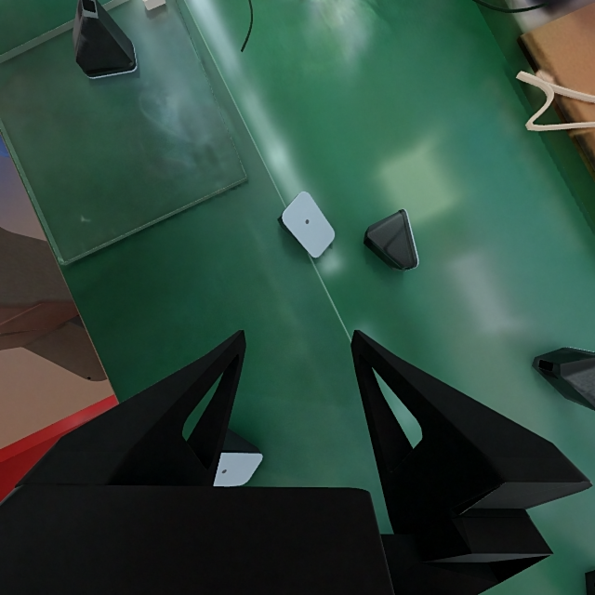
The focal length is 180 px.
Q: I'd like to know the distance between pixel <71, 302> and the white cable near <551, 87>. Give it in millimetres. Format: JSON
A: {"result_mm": 897}
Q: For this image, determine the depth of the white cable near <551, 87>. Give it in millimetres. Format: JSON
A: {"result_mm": 221}
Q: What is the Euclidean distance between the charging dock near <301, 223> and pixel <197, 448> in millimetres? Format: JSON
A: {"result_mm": 204}
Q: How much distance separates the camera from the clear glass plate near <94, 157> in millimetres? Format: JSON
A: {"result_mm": 238}
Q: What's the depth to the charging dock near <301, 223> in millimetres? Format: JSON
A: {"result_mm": 206}
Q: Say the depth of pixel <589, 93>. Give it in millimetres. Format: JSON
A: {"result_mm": 225}
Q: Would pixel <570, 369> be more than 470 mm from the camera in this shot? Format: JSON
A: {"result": false}
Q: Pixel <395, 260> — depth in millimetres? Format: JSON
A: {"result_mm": 209}
